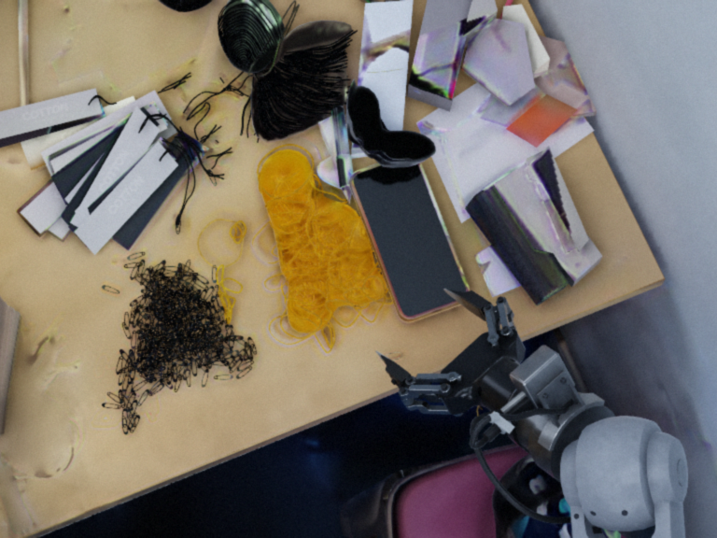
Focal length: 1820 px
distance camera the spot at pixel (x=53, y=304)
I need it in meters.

Depth: 1.88 m.

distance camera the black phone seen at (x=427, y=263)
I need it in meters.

Depth: 1.88 m.

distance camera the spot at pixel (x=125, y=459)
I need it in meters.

Depth: 1.84 m.

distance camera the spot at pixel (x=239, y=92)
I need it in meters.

Depth: 1.95 m.

